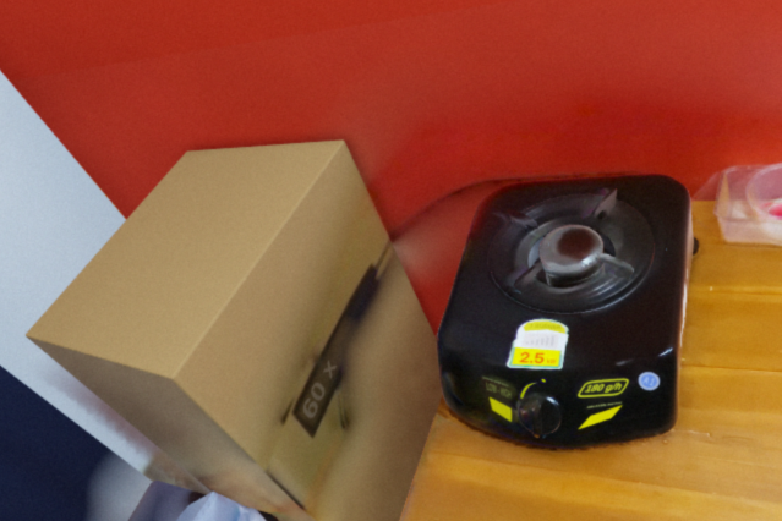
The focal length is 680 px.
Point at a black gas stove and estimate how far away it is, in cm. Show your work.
Location: (485, 368)
Endpoints: (450, 290), (685, 320)
Apparent size = sqrt((685 - 450)^2 + (320 - 290)^2) = 237 px
Real size ≈ 30.5 cm
Depth = focal length * real size / apparent size = 680 * 30.5 / 237 = 87.5 cm
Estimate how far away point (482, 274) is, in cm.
95.9
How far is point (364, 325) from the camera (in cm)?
134.0
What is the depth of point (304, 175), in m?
1.158
